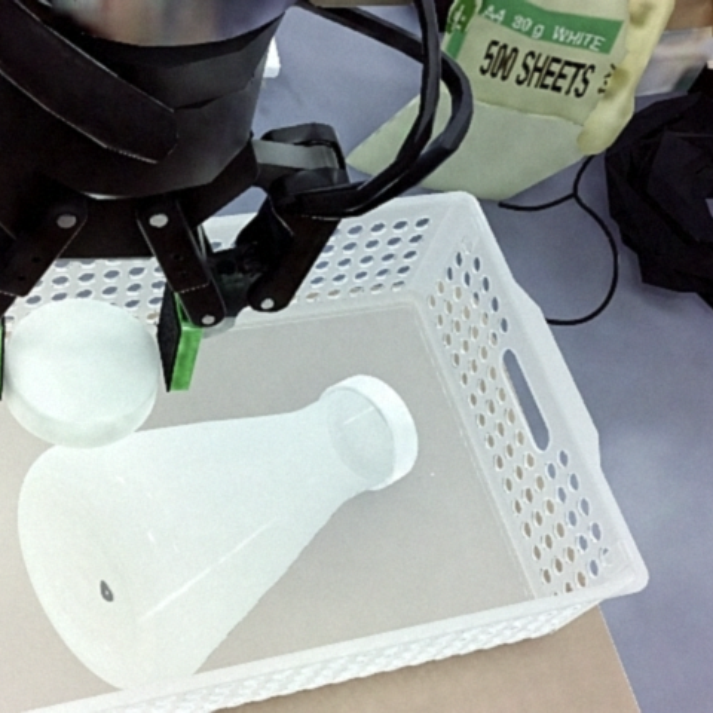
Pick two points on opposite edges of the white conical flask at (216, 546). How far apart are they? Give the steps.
True size ≈ 8.4 cm
Edges: (192, 423), (233, 629)
Size in the image = sqrt((233 - 192)^2 + (629 - 423)^2) = 210 px
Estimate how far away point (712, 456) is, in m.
1.80
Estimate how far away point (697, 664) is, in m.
1.62
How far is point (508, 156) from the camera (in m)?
1.92
